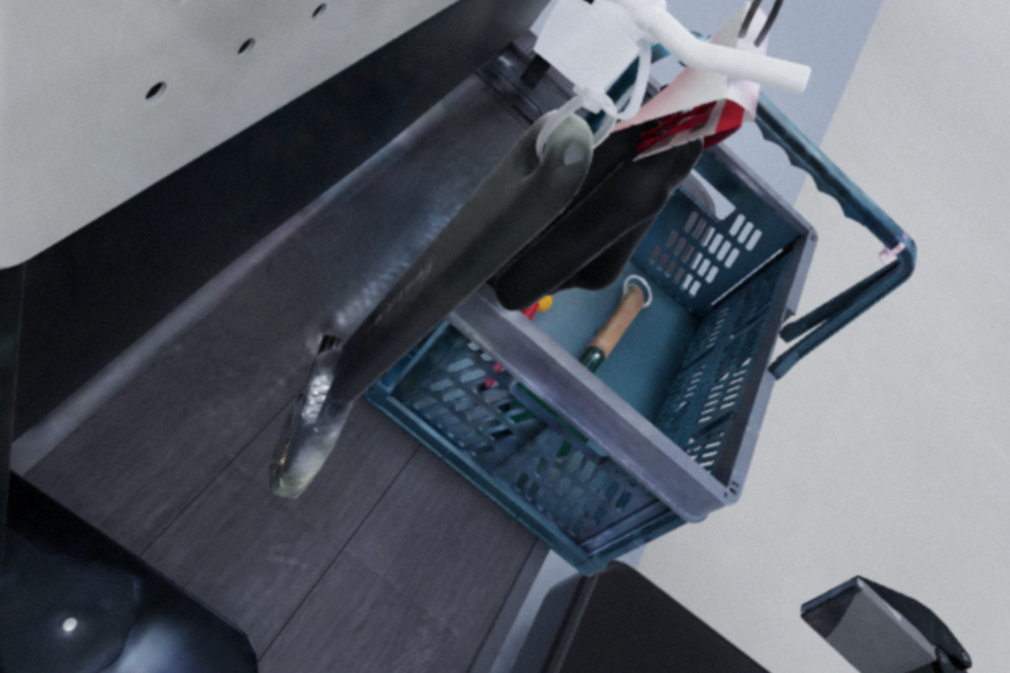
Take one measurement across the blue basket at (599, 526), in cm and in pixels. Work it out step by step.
Real span ≈ 29.8 cm
Opposite edges: (491, 500), (847, 176)
Span in the image = √((847 - 491)² + (500 - 176)²) = 481 px
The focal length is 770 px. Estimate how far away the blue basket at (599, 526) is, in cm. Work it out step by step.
Distance from the camera = focal length × real span / span in the image = 770 × 29.8 / 481 = 47.7 cm
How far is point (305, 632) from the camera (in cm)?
41.7
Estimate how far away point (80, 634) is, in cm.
35.9
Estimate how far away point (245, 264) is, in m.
0.507
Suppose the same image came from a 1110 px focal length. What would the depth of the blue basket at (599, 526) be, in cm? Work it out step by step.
Distance from the camera = focal length × real span / span in the image = 1110 × 29.8 / 481 = 68.8 cm
